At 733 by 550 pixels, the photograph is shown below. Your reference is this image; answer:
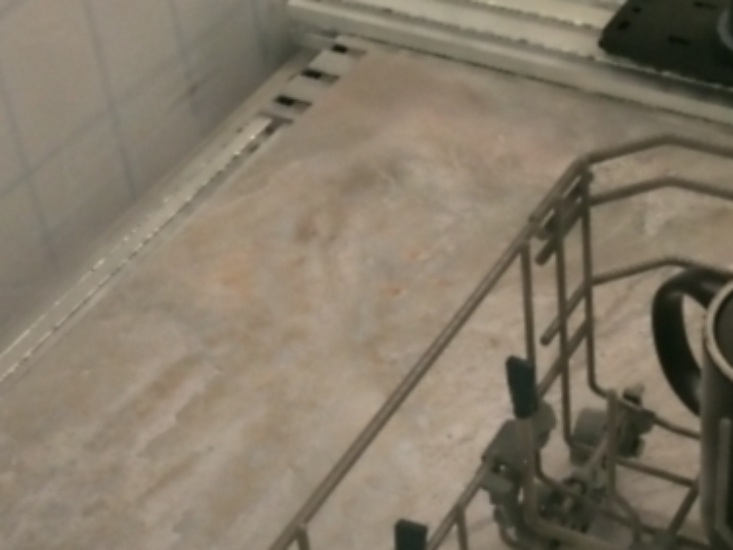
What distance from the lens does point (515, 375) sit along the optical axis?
0.60 m

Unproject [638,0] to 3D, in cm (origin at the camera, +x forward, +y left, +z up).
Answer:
(97.3, -15.9, 16.1)

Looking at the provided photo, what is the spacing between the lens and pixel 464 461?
737mm

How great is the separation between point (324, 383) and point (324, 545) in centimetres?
9.8

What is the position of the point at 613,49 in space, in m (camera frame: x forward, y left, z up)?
(0.948, -0.140, 0.128)

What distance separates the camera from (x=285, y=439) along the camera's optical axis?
2.497 feet

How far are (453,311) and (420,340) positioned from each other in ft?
0.08

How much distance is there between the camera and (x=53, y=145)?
91.7 centimetres

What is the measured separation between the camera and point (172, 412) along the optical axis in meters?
0.78

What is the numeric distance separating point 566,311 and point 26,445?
274mm

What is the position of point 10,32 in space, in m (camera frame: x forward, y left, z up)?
(0.866, 0.179, 0.123)

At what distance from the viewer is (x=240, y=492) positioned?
740 mm

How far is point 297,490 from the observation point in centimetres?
73.7

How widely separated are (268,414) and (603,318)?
0.16 m

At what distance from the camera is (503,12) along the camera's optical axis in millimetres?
1026

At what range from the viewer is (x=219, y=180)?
955mm
